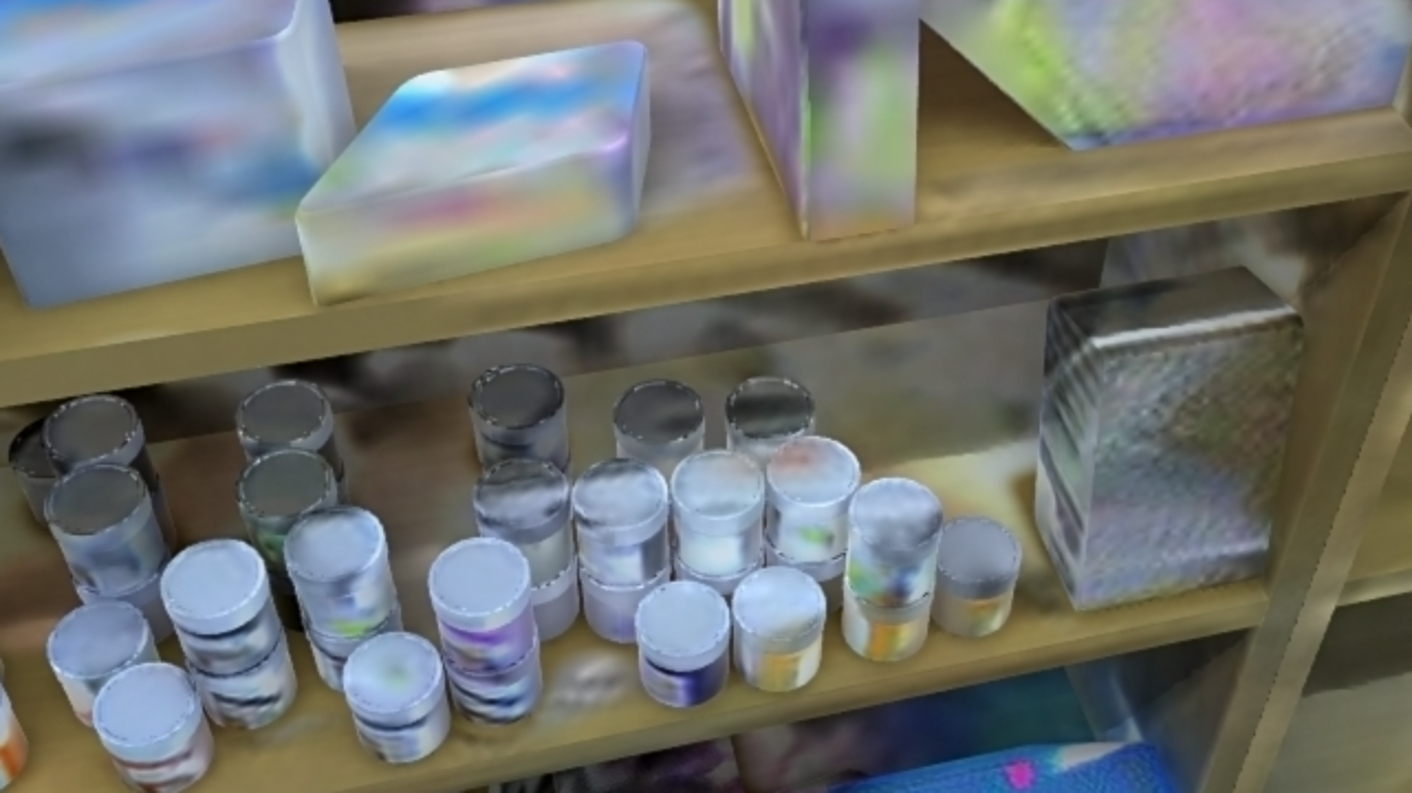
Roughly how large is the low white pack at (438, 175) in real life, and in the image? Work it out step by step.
True size ≈ 15.5 cm
Edge pixels: (297, 208), (649, 127)
Size in the image = sqrt((649 - 297)^2 + (208 - 127)^2) = 361 px
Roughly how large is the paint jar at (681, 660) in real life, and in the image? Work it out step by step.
True size ≈ 7.1 cm
Edge pixels: (681, 581), (681, 707)
Size in the image = 707 - 581 = 126 px
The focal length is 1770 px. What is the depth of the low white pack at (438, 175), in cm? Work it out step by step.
Distance from the camera = focal length * true size / size in the image = 1770 * 15.5 / 361 = 76.0 cm
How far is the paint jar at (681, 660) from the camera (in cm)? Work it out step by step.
Distance from the camera = focal length * true size / size in the image = 1770 * 7.1 / 126 = 99.7 cm
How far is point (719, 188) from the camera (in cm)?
79.3
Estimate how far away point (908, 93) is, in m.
0.741
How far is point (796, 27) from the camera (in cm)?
71.8
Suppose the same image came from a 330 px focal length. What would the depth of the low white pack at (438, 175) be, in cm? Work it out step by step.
Distance from the camera = focal length * true size / size in the image = 330 * 15.5 / 361 = 14.2 cm
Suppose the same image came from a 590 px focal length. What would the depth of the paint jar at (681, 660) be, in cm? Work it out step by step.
Distance from the camera = focal length * true size / size in the image = 590 * 7.1 / 126 = 33.2 cm
